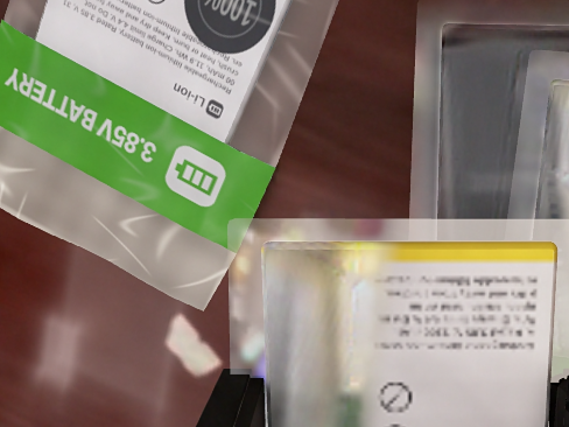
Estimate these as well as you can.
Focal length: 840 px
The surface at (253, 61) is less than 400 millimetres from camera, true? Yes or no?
yes
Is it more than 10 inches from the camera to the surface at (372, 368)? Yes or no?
no
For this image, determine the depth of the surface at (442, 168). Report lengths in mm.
233 millimetres
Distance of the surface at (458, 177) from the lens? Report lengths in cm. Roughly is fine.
23 centimetres
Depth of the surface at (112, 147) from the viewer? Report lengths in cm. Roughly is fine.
26 centimetres
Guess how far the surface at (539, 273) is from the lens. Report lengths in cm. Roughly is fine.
17 centimetres
